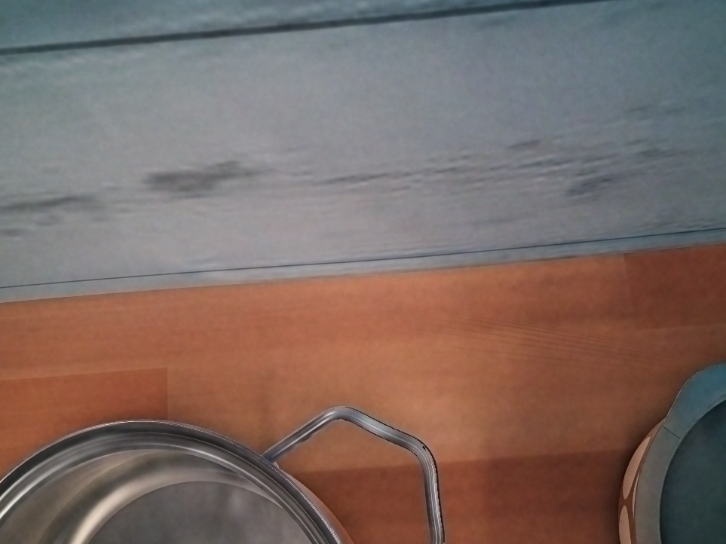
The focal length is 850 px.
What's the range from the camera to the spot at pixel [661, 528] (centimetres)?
I'd estimate 17.3 cm.
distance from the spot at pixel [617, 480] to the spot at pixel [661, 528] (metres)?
Roughly 0.028 m.
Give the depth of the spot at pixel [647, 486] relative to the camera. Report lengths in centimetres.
The spot at pixel [647, 486] sits about 16.9 cm away.
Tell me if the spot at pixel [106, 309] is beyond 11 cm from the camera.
yes
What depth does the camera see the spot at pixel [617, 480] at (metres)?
Estimated at 0.201 m.
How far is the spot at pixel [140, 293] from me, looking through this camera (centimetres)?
The camera is 22.0 cm from the spot at pixel [140, 293].
